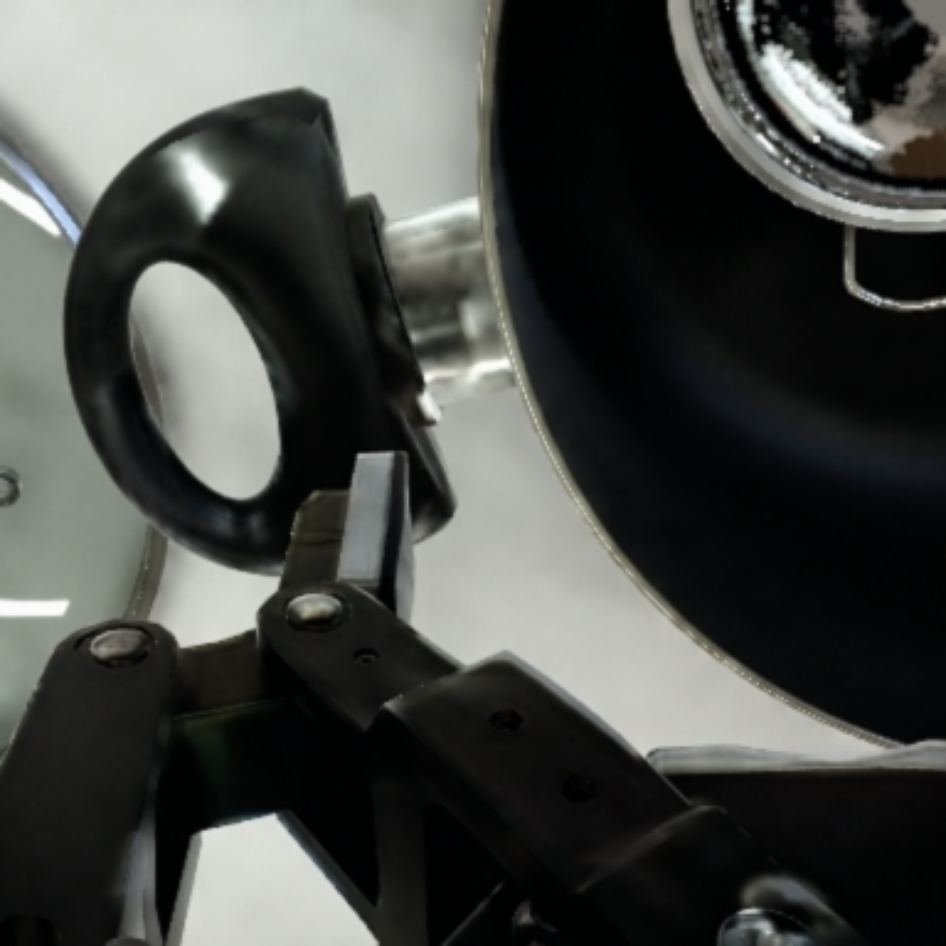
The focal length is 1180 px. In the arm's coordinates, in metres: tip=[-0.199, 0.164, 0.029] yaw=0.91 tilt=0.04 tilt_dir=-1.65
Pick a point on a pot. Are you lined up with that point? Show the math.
Pot: pixel (730, 131)
Spot straight below the gripper: (595, 237)
Error right in the image ≈ 0.016 m
Error up in the image ≈ 0.036 m
Image right, in the arm's axes = (cos(yaw), sin(yaw)) = (cos(0.91), sin(0.91)) = (0.614, 0.790)
Image up, in the arm's axes = (-sin(yaw), cos(yaw)) = (-0.790, 0.614)
Move = error right · image right + error up · image up = 0.016 · (0.614, 0.790) + 0.036 · (-0.790, 0.614) = (-0.019, 0.035) m
Target = tip + move = (-0.199, 0.164) + (-0.019, 0.035) = (-0.218, 0.199) m
Distance to move = √((-0.019)² + 0.035²) = 0.040 m
Lined up (within 0.02 m)? 0.040 ≥ 0.02, so no
